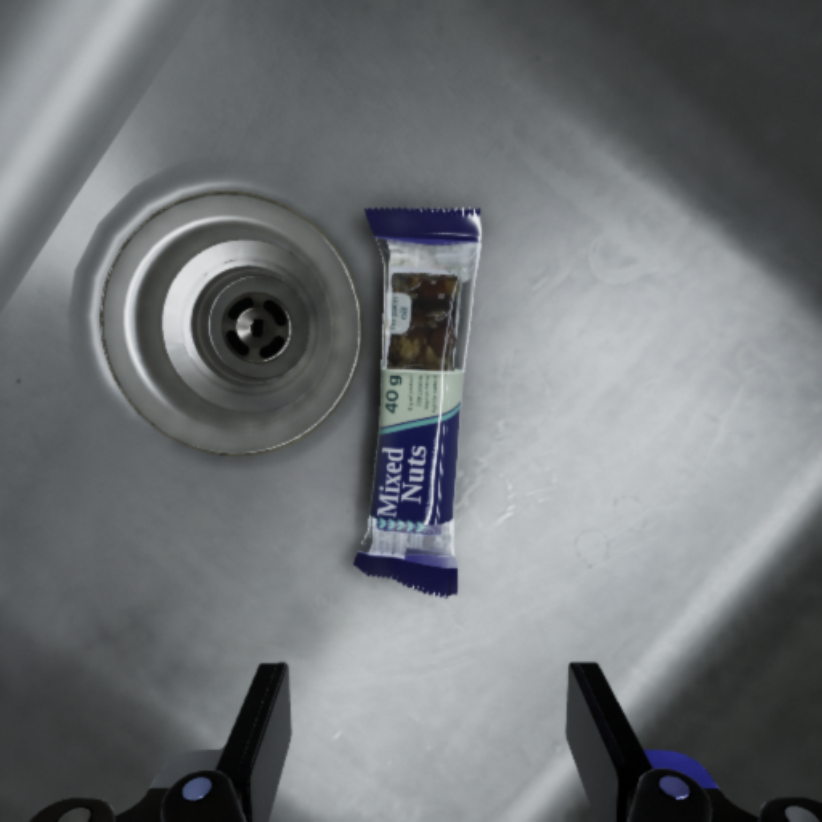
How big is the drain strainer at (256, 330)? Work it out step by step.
Actual size ≈ 3.7 cm
Opposite edges: (256, 292), (256, 364)
Apparent size = 364 - 292 = 72 px
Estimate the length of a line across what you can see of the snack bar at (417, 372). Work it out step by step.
Actual size ≈ 15.9 cm
Opposite edges: (411, 587), (423, 207)
Apparent size = √((423 - 411)² + (587 - 207)²) = 380 px
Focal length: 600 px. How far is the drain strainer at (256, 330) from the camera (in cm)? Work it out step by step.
Depth = focal length × actual size / apparent size = 600 × 3.7 / 72 = 30.8 cm
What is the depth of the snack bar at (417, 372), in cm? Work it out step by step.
Depth = focal length × actual size / apparent size = 600 × 15.9 / 380 = 25.1 cm
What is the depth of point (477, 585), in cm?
27.4
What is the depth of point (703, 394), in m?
0.26
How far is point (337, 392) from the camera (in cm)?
26.7
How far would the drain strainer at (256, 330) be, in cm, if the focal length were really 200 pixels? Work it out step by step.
Depth = focal length × actual size / apparent size = 200 × 3.7 / 72 = 10.3 cm
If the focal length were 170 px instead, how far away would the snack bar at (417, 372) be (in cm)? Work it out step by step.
Depth = focal length × actual size / apparent size = 170 × 15.9 / 380 = 7.1 cm
